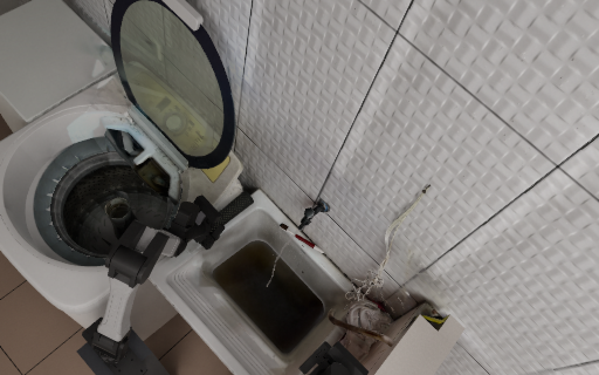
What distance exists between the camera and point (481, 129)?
0.87m

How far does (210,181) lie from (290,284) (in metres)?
0.48

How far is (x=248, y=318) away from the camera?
66.67 inches

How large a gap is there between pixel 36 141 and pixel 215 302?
83.1 cm

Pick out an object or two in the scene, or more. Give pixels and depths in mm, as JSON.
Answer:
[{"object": "glass washing machine lid", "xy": [186, 88], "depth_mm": 1442}]

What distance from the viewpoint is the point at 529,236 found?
936mm

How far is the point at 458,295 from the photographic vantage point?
1.23m

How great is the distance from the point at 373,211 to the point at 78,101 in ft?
3.67

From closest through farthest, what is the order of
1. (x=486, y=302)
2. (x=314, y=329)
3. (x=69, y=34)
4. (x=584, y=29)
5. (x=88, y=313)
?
(x=584, y=29)
(x=486, y=302)
(x=88, y=313)
(x=314, y=329)
(x=69, y=34)

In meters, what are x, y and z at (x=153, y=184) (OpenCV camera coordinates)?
(-0.508, -0.010, 1.711)

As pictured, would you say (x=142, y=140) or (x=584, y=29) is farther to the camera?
(x=142, y=140)

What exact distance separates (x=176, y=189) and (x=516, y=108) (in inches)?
45.56

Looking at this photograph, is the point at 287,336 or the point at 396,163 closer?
the point at 396,163

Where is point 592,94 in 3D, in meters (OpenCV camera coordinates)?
(0.411, -0.131, 0.689)

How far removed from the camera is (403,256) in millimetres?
1309

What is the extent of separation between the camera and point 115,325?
1.19 meters

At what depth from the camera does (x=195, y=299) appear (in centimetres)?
156.0

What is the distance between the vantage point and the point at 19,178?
1.66 metres
